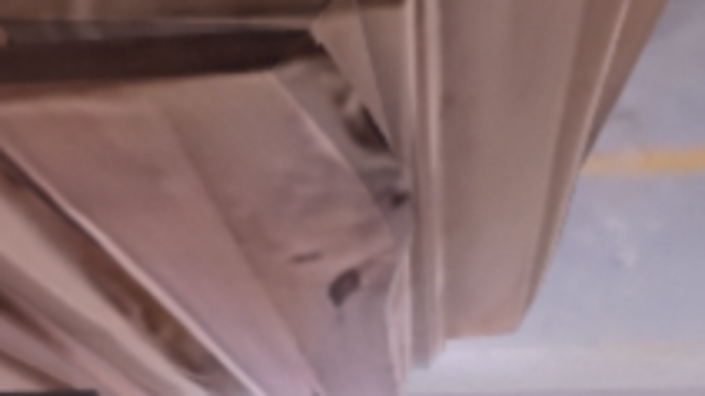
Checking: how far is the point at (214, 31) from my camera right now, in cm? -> I'd estimate 23.9 cm.
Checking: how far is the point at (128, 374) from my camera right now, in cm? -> I'd estimate 56.5 cm.
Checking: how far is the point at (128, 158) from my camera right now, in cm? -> I'd estimate 27.4 cm.
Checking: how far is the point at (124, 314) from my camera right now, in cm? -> I'd estimate 44.5 cm.
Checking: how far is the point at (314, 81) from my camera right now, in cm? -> I'd estimate 24.1 cm.
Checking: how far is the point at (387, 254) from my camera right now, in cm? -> I'd estimate 33.9 cm.
